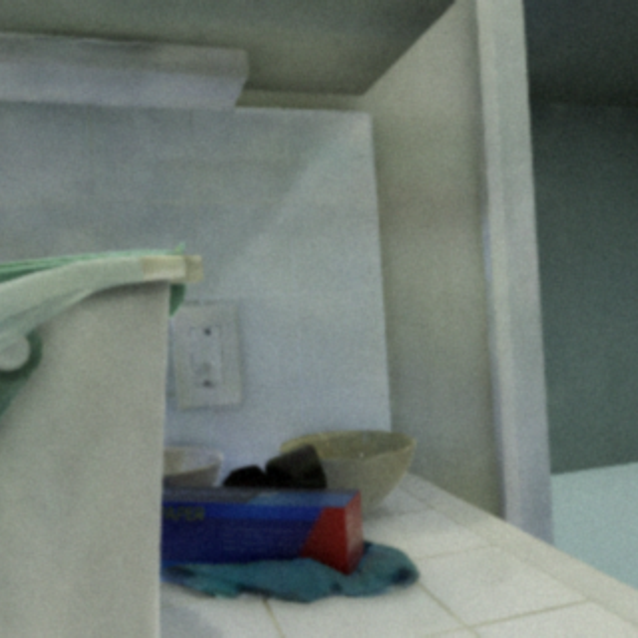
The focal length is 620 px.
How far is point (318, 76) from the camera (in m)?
0.71
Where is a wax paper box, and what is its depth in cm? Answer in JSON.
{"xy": [268, 527], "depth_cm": 47.8}
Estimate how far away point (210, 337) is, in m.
0.71
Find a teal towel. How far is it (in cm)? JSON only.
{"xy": [234, 579], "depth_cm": 46.1}
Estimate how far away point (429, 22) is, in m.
0.59
